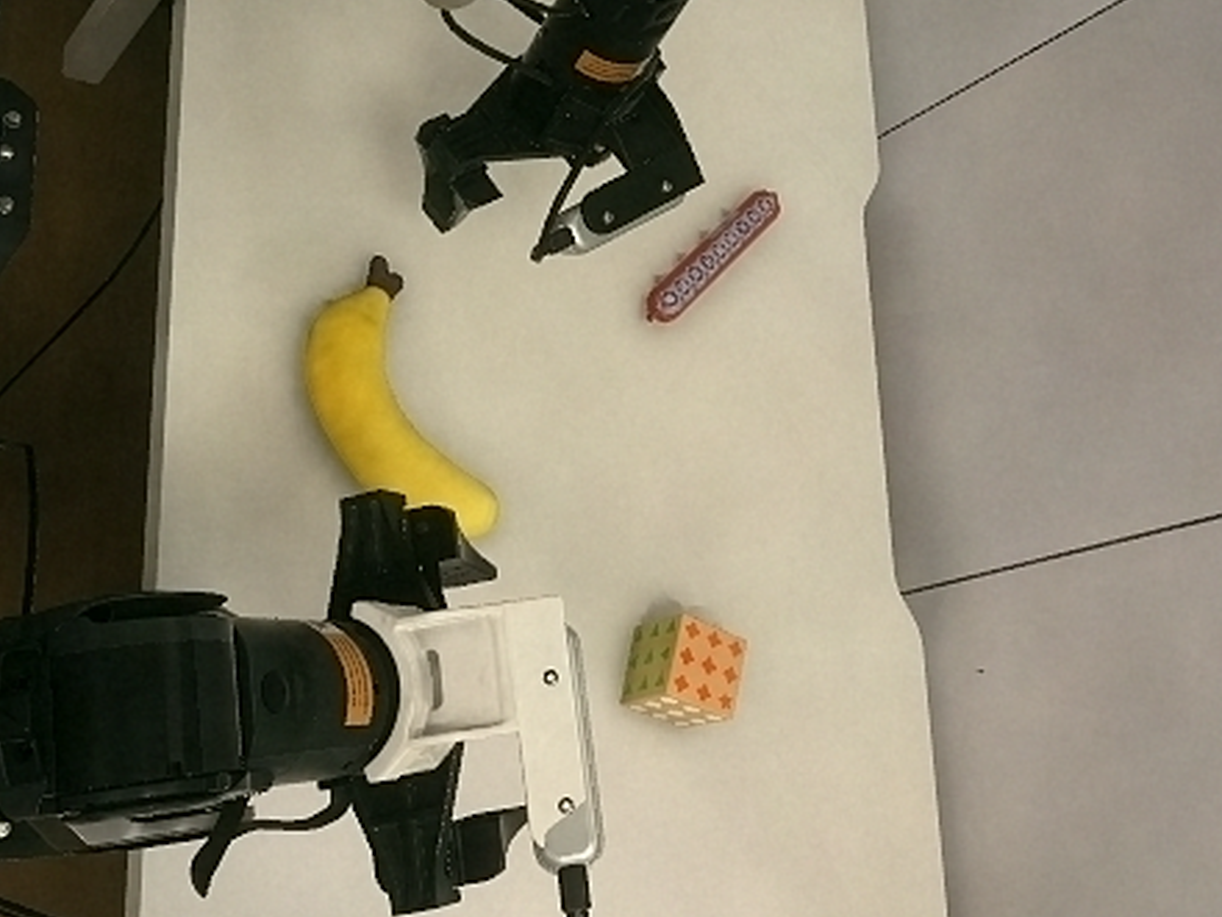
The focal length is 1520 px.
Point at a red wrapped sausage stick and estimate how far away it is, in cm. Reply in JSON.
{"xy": [676, 284], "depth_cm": 111.2}
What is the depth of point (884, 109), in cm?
133.9
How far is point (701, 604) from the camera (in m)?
1.085
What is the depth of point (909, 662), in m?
1.201
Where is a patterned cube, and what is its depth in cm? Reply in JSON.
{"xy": [673, 682], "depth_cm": 98.3}
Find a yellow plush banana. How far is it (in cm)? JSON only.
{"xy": [406, 462], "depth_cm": 91.5}
